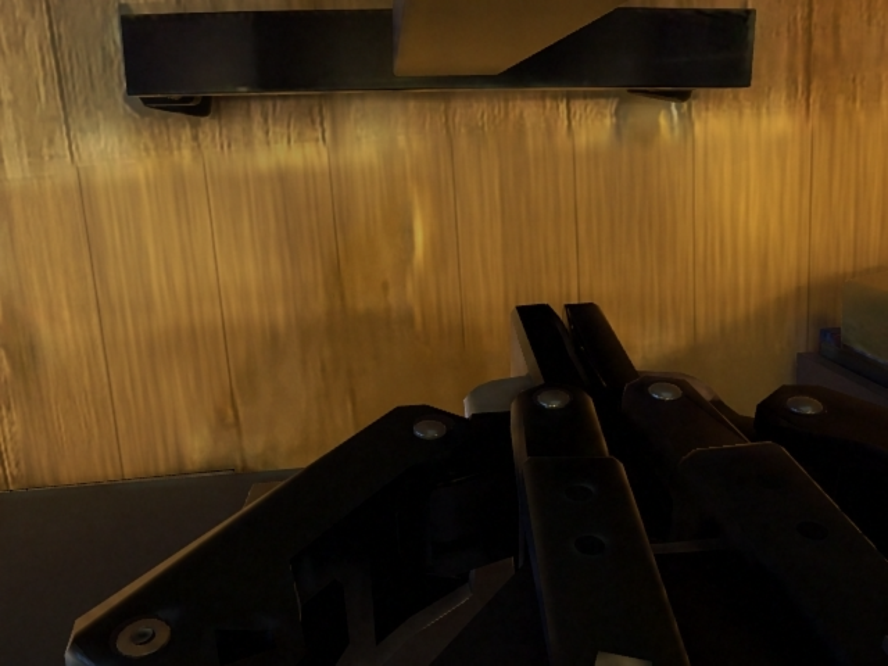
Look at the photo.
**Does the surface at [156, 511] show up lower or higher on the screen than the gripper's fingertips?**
In the photo, the surface at [156, 511] appears lower than the gripper's fingertips.

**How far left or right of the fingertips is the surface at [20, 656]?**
Around 117 mm left.

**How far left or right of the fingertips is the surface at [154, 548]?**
Around 100 mm left.

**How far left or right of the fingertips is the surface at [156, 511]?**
Around 107 mm left.

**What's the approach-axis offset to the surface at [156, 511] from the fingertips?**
87 mm.

